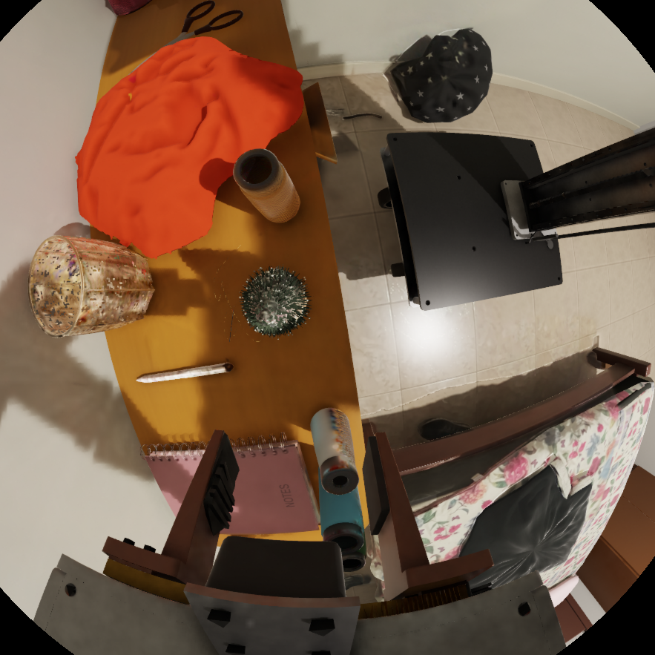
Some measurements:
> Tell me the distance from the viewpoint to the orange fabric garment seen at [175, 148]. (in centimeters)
21 centimeters.
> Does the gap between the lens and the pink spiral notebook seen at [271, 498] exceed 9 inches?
Yes.
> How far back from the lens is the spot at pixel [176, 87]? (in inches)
8 inches.
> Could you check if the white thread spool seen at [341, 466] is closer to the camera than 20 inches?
Yes.
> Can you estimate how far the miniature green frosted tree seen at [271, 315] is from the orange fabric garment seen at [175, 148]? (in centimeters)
21 centimeters.
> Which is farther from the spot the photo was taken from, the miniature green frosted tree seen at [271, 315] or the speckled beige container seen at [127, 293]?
The speckled beige container.
